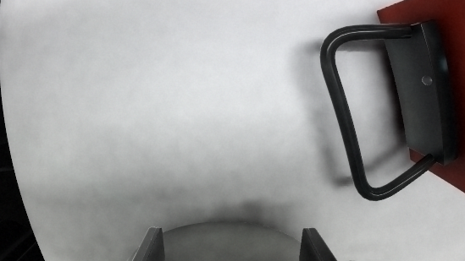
Prompt: Find which of the point at column 351, row 48 and the point at column 163, row 165 is closer to the robot's fingertips.
Response: The point at column 163, row 165

